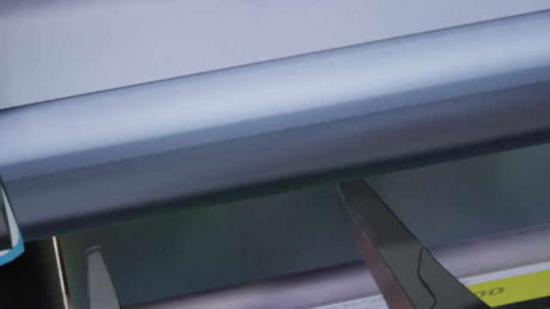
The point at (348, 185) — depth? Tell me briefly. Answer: 447 mm.
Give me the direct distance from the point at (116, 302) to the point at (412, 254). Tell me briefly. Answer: I get 77 mm.
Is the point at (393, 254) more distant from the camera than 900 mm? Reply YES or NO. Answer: NO
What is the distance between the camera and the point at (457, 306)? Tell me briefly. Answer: I'd estimate 431 mm.
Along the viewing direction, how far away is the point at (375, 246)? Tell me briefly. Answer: It's roughly 439 mm from the lens.
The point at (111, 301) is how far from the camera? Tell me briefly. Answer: It's 435 mm away.
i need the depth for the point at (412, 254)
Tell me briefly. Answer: 438 mm or so.
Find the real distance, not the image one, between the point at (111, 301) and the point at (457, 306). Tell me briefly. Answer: Around 89 mm.
